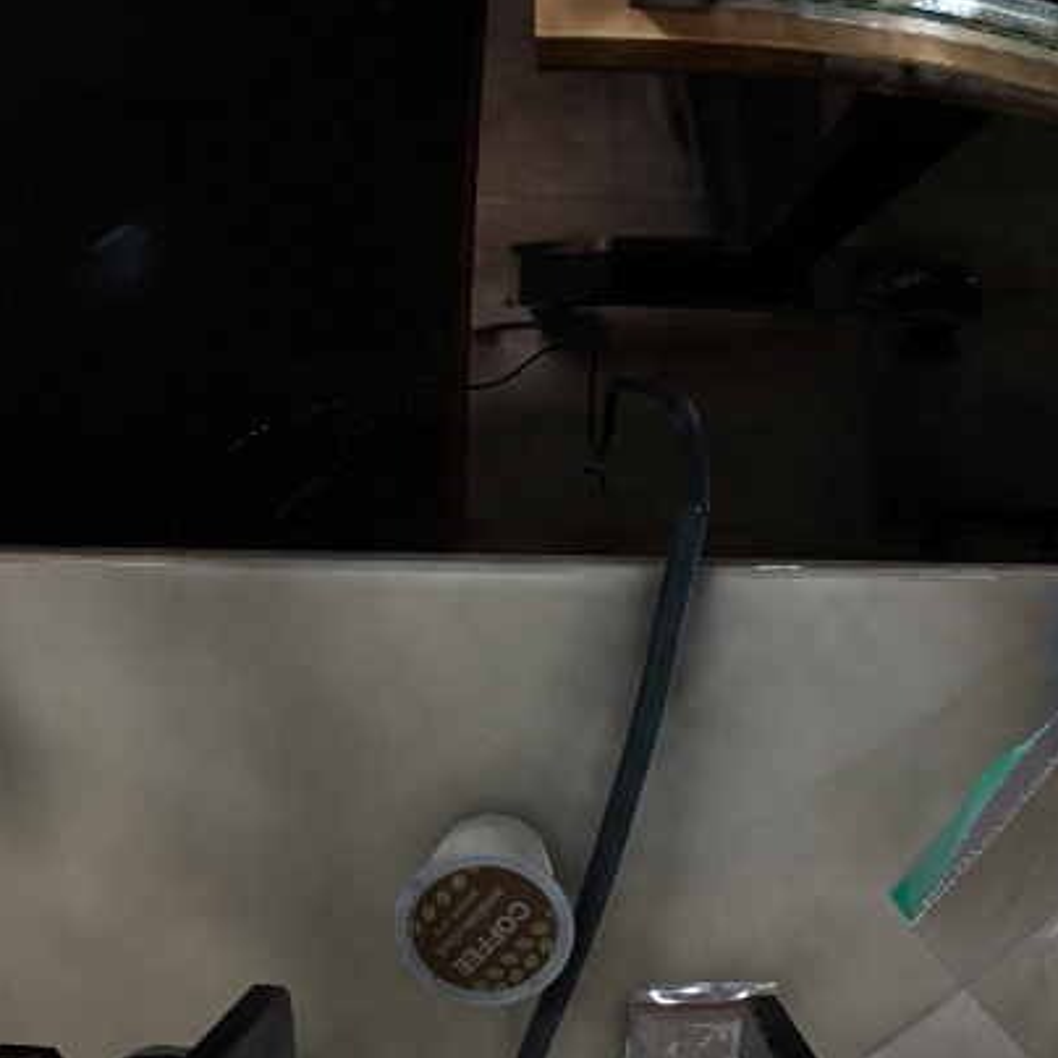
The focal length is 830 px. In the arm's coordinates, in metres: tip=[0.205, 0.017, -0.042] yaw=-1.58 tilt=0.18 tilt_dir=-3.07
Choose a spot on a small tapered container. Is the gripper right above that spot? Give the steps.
Small tapered container: at (475, 936)
Going straight down, the gripper lands at: (522, 898)
Offset right in the picture ~ -0.013 m
Offset up in the picture ~ -0.011 m
Picture right, in the arm's axes = (cos(yaw), sin(yaw)) = (cos(-1.58), sin(-1.58)) = (-0.009, -1.000)
Picture up, in the arm's axes = (-sin(yaw), cos(yaw)) = (1.000, -0.009)
Move = offset right * picture right + offset up * picture up = -0.013 * (-0.009, -1.000) + (-0.011) * (1.000, -0.009) = (-0.011, 0.013) m
Target = tip + move = (0.205, 0.017) + (-0.011, 0.013) = (0.194, 0.030) m
Length of the move = sqrt((-0.011)**2 + 0.013**2) = 0.017 m
Lined up (within 0.02 m)? 0.017 < 0.02, so yes
